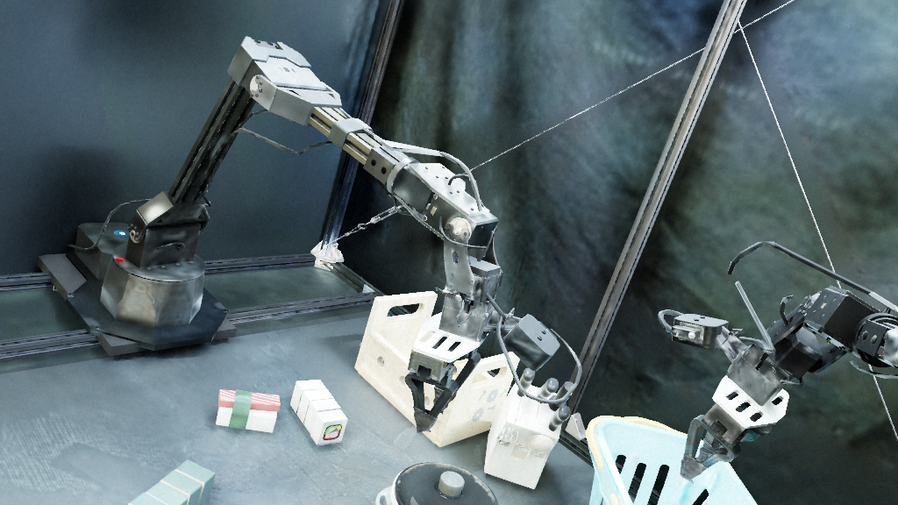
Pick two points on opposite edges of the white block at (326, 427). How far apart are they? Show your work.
Real size ≈ 4.3 cm
Edge pixels: (312, 429), (346, 425)
Size in pixels = √((346 - 312)² + (429 - 425)²) = 34 px
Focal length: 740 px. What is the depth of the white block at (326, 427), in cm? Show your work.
Depth = focal length × real size / size in pixels = 740 × 4.3 / 34 = 93.6 cm
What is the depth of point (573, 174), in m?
1.101
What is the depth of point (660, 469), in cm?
103.8
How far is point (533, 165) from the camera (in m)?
1.147
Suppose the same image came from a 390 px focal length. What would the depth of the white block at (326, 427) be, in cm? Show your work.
Depth = focal length × real size / size in pixels = 390 × 4.3 / 34 = 49.3 cm
